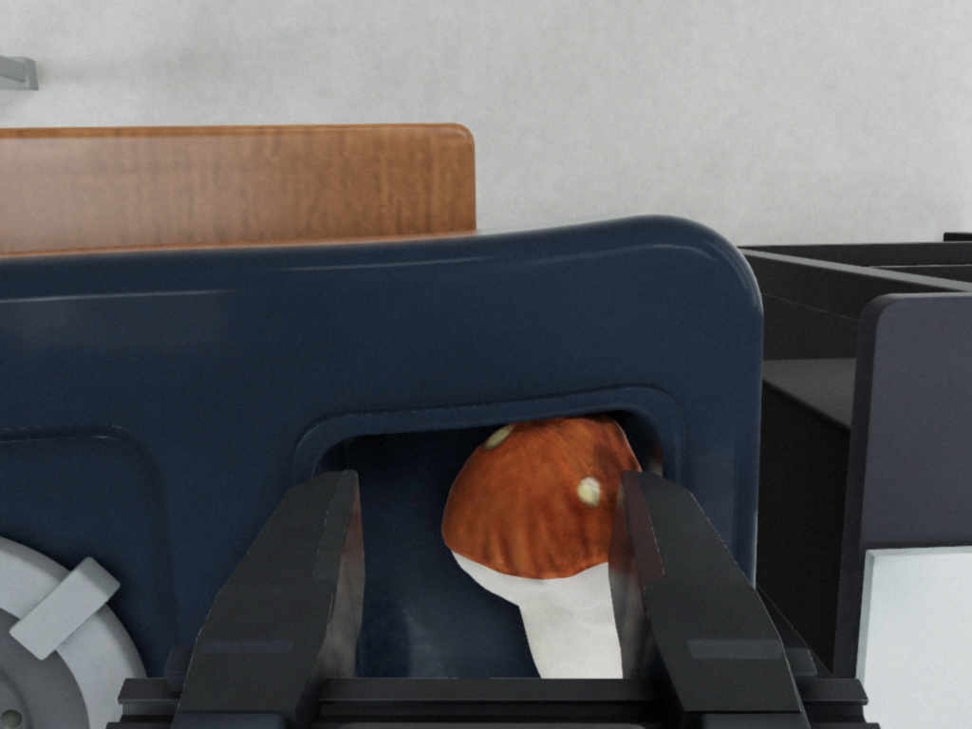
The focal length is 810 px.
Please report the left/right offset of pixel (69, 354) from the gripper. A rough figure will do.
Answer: Left by 0.08 meters.
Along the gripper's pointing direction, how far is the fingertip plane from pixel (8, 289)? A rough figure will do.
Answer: 0.03 meters.
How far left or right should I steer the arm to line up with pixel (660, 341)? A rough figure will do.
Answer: Right by 0.03 meters.
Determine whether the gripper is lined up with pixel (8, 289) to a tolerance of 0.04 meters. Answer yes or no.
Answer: No.
